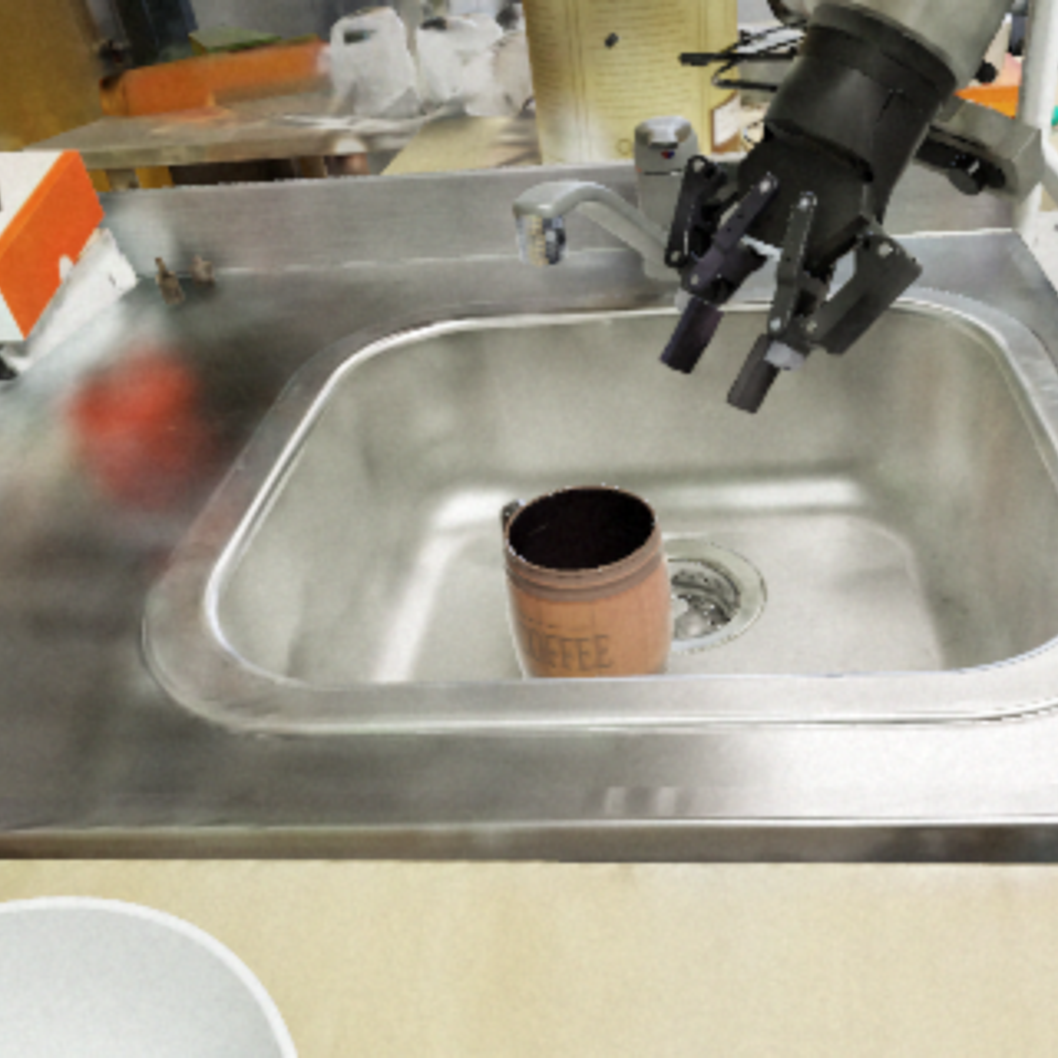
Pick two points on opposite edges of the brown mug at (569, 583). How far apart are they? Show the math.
True size ≈ 9.0 cm
Endpoints: (506, 587), (671, 578)
Size in pixels = √((671 - 506)² + (587 - 578)²) = 165 px
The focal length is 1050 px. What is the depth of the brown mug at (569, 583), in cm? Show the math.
Distance = focal length × true size / size in pixels = 1050 × 9.0 / 165 = 57.3 cm
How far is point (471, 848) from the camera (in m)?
0.375
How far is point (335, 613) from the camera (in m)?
0.624
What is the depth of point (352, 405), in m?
0.671
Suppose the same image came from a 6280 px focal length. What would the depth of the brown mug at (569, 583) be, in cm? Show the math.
Distance = focal length × true size / size in pixels = 6280 × 9.0 / 165 = 342.5 cm
